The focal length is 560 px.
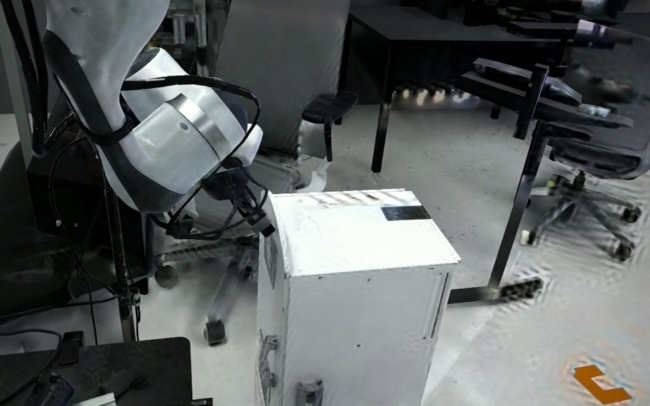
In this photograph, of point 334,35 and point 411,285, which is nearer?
point 411,285

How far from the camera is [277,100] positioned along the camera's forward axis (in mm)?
1968

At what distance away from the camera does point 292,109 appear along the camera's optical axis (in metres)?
1.963

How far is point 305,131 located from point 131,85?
139.1 centimetres

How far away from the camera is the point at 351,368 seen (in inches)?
40.23

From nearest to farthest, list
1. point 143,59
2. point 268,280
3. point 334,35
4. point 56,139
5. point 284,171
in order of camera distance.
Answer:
point 56,139 → point 143,59 → point 268,280 → point 334,35 → point 284,171

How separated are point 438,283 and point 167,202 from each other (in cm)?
51.3

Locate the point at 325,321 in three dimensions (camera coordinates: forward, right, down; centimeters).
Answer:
(94.4, 0.1, 20.1)

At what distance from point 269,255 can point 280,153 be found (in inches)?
44.39

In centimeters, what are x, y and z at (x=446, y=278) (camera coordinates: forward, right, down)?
(96.6, 21.0, 13.1)

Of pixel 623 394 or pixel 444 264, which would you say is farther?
pixel 623 394

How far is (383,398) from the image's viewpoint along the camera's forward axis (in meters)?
1.090

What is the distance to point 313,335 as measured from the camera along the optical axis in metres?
0.955

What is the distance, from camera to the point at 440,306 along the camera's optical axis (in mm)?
995

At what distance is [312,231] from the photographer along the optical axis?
991mm

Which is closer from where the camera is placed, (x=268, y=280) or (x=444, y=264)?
(x=444, y=264)

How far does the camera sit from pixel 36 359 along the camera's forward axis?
85.2cm

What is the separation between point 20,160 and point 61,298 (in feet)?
2.985

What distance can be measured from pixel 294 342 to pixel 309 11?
119.0 cm

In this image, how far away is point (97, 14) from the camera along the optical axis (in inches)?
17.94

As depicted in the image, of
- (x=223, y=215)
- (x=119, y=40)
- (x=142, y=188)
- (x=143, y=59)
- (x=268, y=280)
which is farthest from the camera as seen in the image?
(x=223, y=215)

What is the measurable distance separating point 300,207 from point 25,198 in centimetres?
157.2

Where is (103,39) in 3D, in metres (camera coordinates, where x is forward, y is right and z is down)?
(0.474, -0.188, -0.139)
